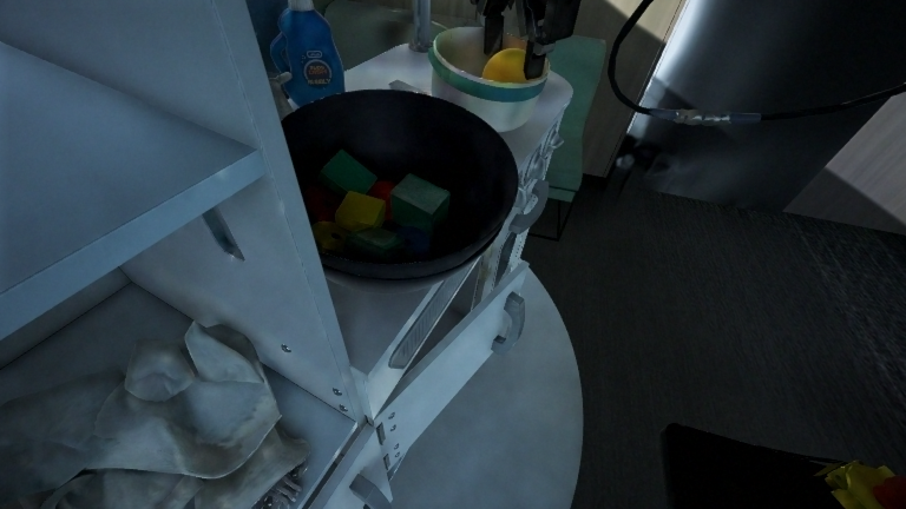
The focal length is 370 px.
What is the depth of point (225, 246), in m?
0.184
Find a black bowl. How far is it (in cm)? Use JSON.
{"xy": [341, 276], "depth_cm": 20.6}
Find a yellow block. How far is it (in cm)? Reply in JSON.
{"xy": [369, 211], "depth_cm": 26.9}
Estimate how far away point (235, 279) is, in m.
0.204
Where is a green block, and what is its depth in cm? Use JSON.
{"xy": [340, 170], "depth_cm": 28.0}
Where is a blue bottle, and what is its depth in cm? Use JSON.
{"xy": [312, 57], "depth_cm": 39.9}
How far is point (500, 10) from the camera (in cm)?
39.1
